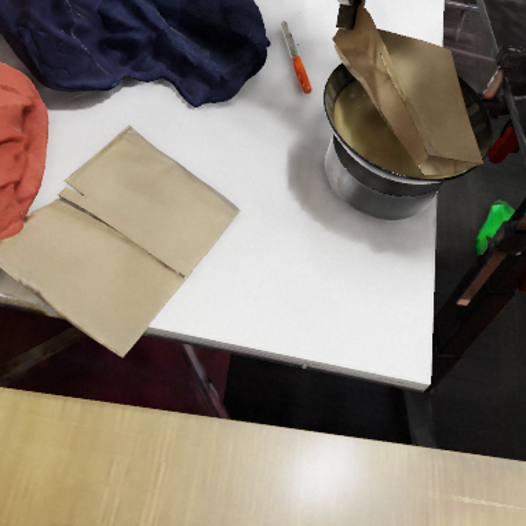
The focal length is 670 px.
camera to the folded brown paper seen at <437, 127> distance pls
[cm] roughly 71.2 cm
